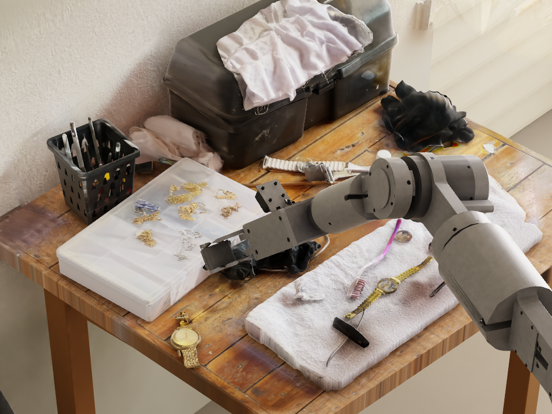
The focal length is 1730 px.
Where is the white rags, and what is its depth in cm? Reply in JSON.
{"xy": [315, 29], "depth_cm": 270.5}
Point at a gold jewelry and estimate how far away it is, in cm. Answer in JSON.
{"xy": [196, 189], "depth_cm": 261.5}
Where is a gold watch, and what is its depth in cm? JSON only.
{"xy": [190, 340], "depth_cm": 241.5}
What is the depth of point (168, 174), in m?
2.64
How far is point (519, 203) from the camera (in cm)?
268.9
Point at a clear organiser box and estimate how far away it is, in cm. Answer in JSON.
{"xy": [107, 243], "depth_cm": 251.5}
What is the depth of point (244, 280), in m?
2.51
